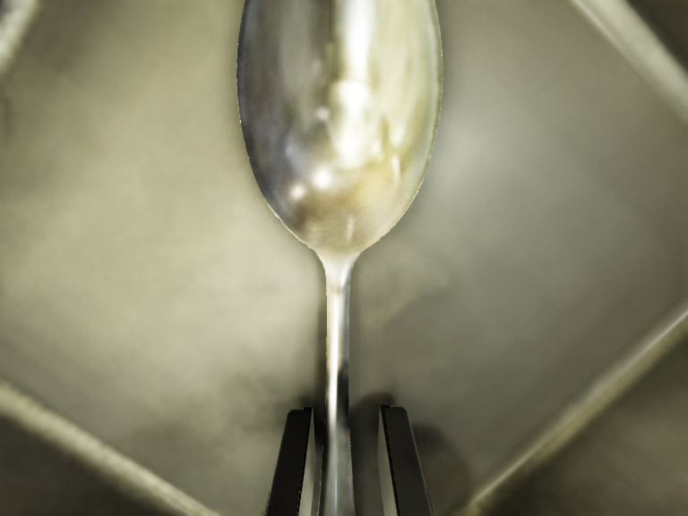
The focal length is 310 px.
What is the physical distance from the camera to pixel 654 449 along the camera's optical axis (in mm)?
77

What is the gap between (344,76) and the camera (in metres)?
0.068

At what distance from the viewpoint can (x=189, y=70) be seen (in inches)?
2.91

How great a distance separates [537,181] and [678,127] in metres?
0.035

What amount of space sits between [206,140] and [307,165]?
26 millimetres

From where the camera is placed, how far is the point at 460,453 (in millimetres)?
96

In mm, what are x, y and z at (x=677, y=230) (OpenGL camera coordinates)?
(86, 7, -81)

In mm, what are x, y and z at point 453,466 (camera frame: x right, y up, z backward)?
(34, -64, -97)

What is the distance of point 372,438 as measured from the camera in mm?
95

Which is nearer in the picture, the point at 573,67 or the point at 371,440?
the point at 573,67

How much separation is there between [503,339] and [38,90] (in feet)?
0.440

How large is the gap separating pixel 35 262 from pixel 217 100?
0.066m

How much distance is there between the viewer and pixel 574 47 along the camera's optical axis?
0.238 ft

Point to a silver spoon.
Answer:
(347, 61)

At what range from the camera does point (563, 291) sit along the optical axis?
8.5 cm

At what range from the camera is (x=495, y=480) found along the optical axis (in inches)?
3.81
